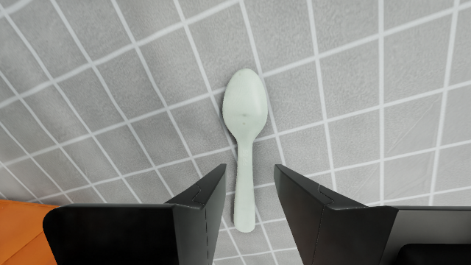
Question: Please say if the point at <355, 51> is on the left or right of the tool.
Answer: With the gripper as reference, the point at <355, 51> sits to the right.

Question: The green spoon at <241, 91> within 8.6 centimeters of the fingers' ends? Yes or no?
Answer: yes

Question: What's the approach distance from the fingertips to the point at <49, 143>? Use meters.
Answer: The forward offset of the point at <49, 143> from the gripper's fingertips along the tool axis is 0.041 meters.

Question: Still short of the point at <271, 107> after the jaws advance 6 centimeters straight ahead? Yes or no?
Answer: no

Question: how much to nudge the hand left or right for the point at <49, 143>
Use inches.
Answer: Seen from the wrist camera, the point at <49, 143> is offset from the fingertips by 7.2 inches to the left.

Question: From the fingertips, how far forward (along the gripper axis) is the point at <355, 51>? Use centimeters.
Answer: To be level with the point at <355, 51>, the gripper must still advance 1.8 centimeters.

